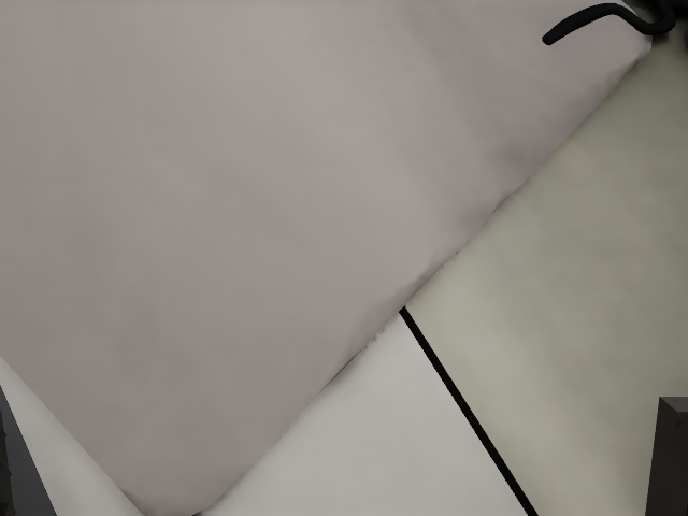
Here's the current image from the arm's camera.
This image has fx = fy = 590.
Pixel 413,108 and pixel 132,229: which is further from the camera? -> pixel 413,108
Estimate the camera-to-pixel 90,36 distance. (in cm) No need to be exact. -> 13cm
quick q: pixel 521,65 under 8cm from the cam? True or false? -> false
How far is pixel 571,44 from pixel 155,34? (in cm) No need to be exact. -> 10cm
